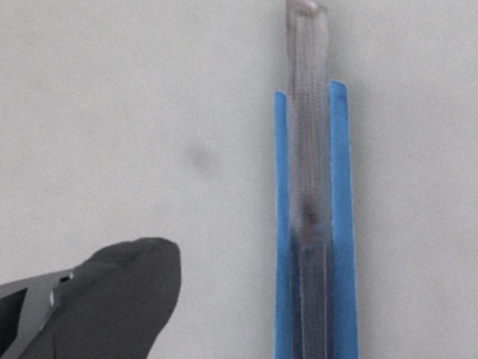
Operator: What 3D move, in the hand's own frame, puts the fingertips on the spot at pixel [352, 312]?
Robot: 0.1 inches right; 1.3 inches down; 2.0 inches forward
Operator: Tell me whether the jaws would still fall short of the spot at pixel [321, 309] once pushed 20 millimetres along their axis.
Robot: yes
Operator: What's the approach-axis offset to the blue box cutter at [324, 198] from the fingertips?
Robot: around 2.4 inches
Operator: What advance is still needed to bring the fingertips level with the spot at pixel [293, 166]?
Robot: around 2.4 inches
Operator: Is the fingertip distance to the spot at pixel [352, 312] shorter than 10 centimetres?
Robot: yes
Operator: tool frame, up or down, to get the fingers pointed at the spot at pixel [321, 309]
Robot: down
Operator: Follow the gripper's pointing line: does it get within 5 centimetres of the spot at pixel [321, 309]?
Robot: yes
